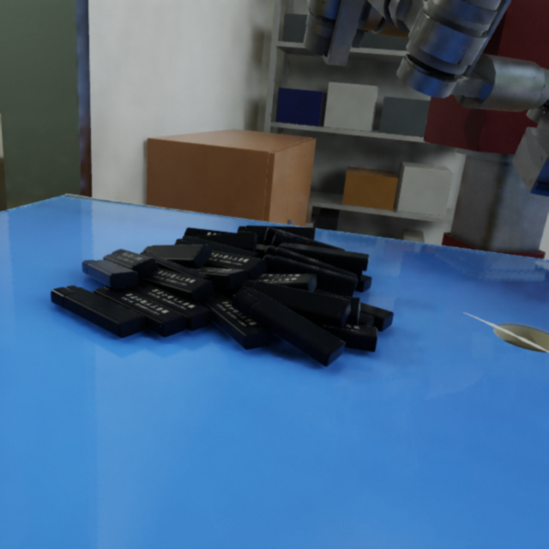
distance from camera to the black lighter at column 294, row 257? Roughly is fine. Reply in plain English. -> The camera is separated from the black lighter at column 294, row 257 by 43 centimetres.
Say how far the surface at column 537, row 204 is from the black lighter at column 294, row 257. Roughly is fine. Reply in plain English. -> The 3D distance between the surface at column 537, row 204 and the black lighter at column 294, row 257 comes to 65 centimetres.
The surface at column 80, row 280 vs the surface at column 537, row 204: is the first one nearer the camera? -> Yes
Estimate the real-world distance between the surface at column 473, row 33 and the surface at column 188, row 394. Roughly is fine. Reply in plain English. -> In the real scene, the surface at column 473, row 33 and the surface at column 188, row 394 are separated by 45 centimetres, point to point.
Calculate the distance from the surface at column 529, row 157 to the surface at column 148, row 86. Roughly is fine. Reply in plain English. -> The Euclidean distance from the surface at column 529, row 157 to the surface at column 148, row 86 measures 149 centimetres.
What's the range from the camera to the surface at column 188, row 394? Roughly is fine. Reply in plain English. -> The photo places the surface at column 188, row 394 at a depth of 28 centimetres.
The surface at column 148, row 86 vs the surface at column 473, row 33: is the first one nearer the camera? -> No
